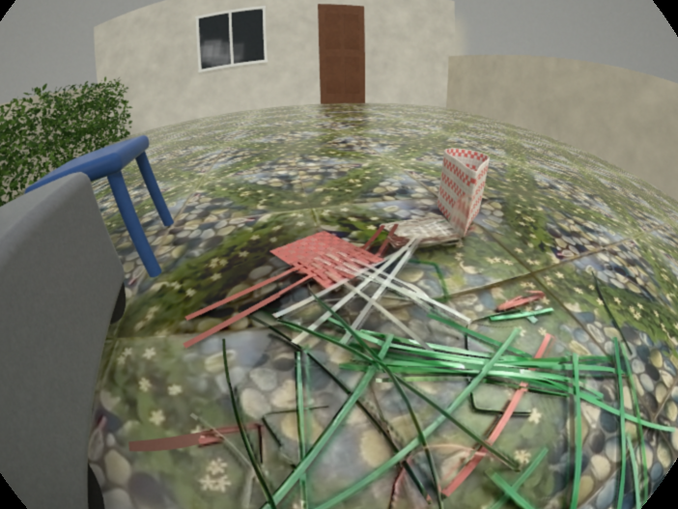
Straight-line distance, point (323, 250) to the green strip seen at (577, 392) in cm?
52.1cm
Straight-line distance, point (336, 316) to point (103, 224) in cm?
41.0cm
Straight-line distance, point (468, 384) to point (577, 414) in cm?
17.3cm
